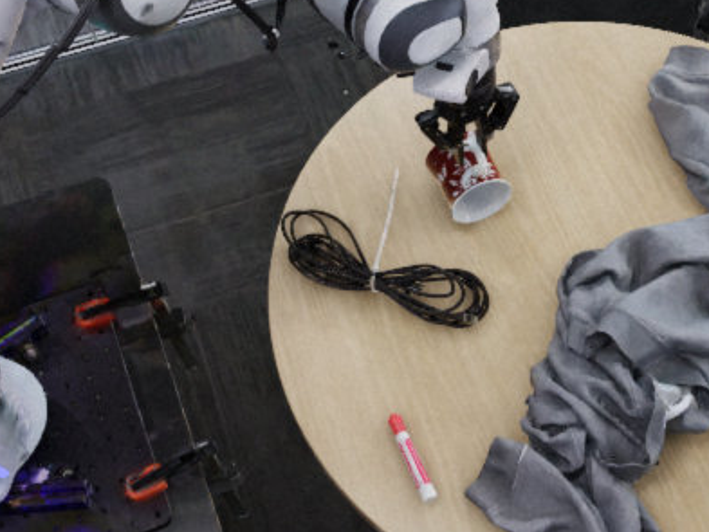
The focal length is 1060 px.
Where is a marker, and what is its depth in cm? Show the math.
Position in the image: (423, 478)
Endpoints: (400, 433), (431, 501)
Apparent span = √((431 − 400)² + (501 − 433)²) = 75 px
Physical span ≈ 9.3 cm
Distance from the camera = focal length × physical span ÷ apparent span = 1060 × 9.3 ÷ 75 = 131.4 cm
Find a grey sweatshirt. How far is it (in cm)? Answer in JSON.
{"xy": [708, 339], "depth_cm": 132.4}
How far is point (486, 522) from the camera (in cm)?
130.0
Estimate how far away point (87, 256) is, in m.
1.255
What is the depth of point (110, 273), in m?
1.246
